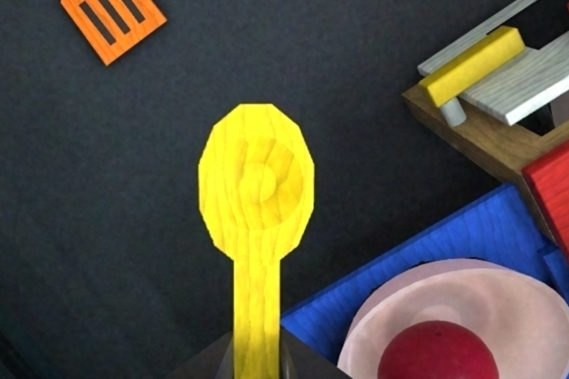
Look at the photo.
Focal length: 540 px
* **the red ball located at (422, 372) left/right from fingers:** Right by 65mm
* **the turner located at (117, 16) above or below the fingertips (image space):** Above
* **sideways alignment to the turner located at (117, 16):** Left by 77mm
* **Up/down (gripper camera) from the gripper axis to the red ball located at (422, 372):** Down
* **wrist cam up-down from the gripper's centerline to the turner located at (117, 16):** Up by 98mm
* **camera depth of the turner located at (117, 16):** 286mm
